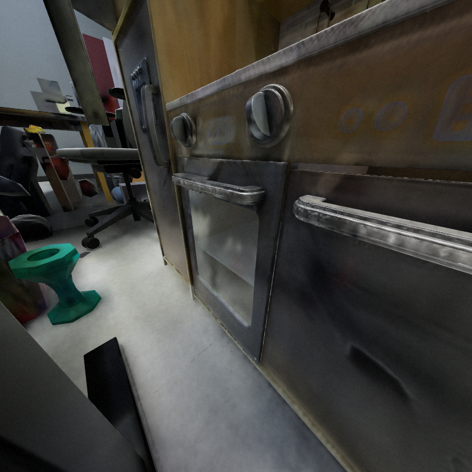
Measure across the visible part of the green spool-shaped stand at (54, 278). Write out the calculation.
True span ≈ 24.5 cm
Opposite edges: (37, 248), (77, 319)
Span in pixels = √((77 - 37)² + (319 - 248)²) = 81 px
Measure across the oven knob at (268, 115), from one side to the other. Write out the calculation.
True span ≈ 3.8 cm
Opposite edges: (245, 115), (283, 115)
Span in pixels = 283 - 245 = 38 px
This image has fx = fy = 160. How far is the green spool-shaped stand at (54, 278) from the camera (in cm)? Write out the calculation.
Distance from the camera = focal length · true span / span in pixels = 160 · 24.5 / 81 = 48.4 cm
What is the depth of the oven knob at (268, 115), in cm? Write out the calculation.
Distance from the camera = focal length · true span / span in pixels = 160 · 3.8 / 38 = 16.0 cm
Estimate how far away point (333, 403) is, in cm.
24.9
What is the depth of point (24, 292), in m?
0.482
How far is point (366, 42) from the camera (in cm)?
11.8
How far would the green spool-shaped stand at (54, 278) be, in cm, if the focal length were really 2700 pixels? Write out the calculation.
Distance from the camera = focal length · true span / span in pixels = 2700 · 24.5 / 81 = 816.7 cm
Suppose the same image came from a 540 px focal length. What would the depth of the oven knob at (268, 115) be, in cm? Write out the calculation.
Distance from the camera = focal length · true span / span in pixels = 540 · 3.8 / 38 = 54.0 cm
